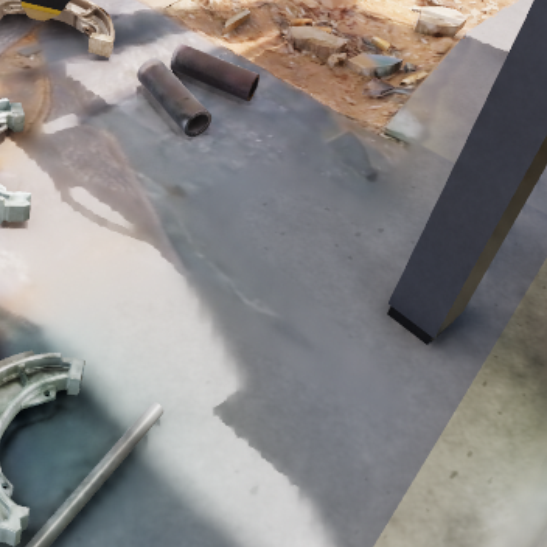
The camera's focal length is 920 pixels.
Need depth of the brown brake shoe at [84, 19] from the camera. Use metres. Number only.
0.836
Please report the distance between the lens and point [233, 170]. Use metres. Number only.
0.770
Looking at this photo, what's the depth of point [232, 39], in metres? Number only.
0.951
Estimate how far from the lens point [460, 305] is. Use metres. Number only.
0.673
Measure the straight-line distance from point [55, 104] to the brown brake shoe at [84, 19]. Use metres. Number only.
0.110
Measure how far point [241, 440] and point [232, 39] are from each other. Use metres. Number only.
0.505
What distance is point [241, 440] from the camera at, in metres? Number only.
0.587
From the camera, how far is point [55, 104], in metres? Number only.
0.774
